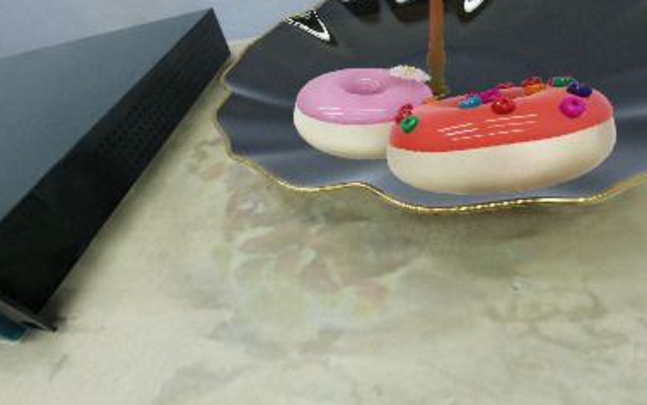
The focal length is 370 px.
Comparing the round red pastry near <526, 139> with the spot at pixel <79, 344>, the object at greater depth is the spot at pixel <79, 344>.
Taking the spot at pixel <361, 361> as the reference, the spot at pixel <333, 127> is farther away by 1.4 inches.
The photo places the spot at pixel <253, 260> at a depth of 6.5 inches.
